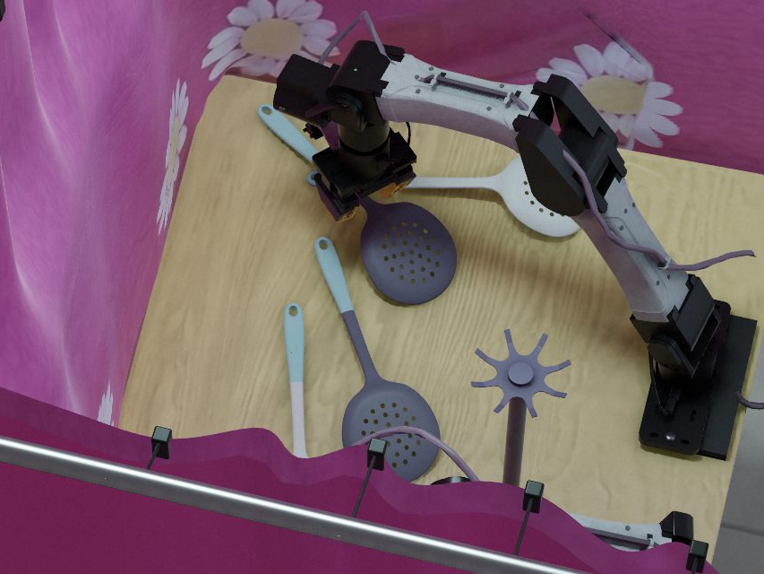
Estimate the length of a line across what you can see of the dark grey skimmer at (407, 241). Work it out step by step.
Real span ≈ 12.1 cm
Edge pixels: (404, 201), (412, 304)
Span in the image = √((412 - 404)² + (304 - 201)²) = 103 px
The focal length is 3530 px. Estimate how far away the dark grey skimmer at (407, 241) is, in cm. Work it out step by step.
Depth = focal length · real span / span in the image = 3530 · 12.1 / 103 = 414.7 cm
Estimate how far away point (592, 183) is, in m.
3.741
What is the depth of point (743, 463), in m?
4.809
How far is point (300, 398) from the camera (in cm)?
399.6
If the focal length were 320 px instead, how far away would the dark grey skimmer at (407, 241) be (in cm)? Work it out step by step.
Depth = focal length · real span / span in the image = 320 · 12.1 / 103 = 37.6 cm
